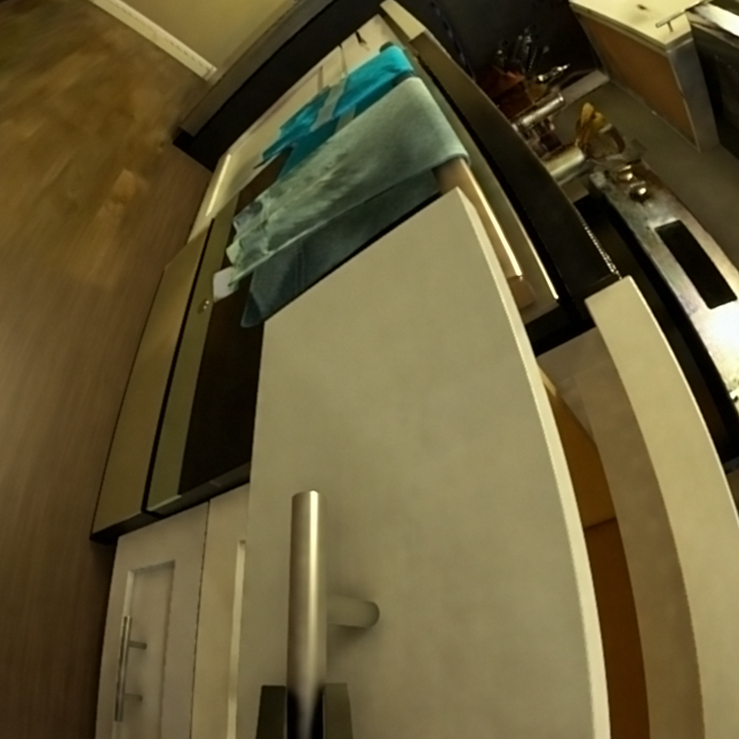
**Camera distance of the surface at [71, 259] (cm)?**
About 94.5 centimeters.

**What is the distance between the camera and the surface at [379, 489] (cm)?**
17.4 centimeters or so.

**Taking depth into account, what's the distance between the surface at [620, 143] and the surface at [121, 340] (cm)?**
My estimate is 136.1 centimeters.

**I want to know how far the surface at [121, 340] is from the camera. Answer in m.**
That's 0.983 meters.

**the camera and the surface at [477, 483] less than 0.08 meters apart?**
no

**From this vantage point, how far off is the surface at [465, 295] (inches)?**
The camera is 7.5 inches from the surface at [465, 295].

